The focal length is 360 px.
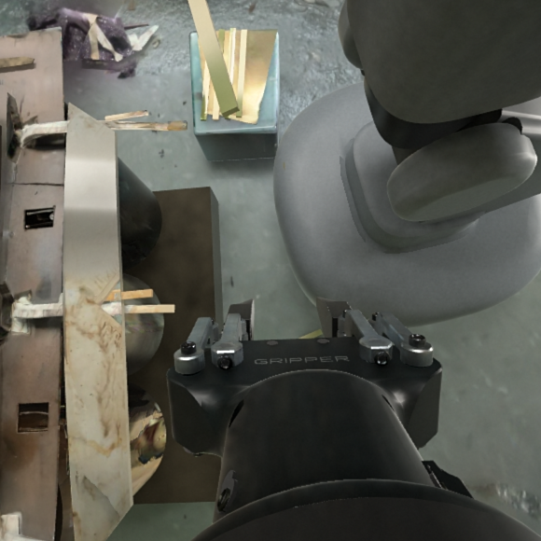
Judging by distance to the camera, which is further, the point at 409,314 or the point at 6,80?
the point at 409,314

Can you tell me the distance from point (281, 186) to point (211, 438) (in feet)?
2.321

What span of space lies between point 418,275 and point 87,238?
1.912ft

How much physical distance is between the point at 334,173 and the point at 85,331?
1.816 feet

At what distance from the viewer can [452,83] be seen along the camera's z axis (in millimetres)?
264

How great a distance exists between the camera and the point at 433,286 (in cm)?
70.5

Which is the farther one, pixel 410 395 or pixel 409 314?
pixel 409 314

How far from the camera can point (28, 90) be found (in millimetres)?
510

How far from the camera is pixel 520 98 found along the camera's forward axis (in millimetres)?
308

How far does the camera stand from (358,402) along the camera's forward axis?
0.267 ft

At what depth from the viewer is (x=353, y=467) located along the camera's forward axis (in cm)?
6.0

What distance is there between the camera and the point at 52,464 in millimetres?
428

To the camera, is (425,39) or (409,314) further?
(409,314)

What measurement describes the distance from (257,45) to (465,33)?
845 mm

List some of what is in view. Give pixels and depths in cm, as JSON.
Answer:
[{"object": "pale blue-grey box", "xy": [233, 138], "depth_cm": 92.1}, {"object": "whitish band", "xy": [23, 312], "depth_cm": 44.0}, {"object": "pale board", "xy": [86, 261], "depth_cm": 42.5}, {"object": "tan sheet", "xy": [256, 63], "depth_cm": 91.8}]

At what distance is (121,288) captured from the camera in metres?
0.421

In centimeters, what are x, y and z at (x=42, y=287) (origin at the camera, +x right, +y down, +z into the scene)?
(-30.1, 2.3, 46.7)

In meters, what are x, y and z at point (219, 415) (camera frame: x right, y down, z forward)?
(-0.015, 0.043, 0.104)
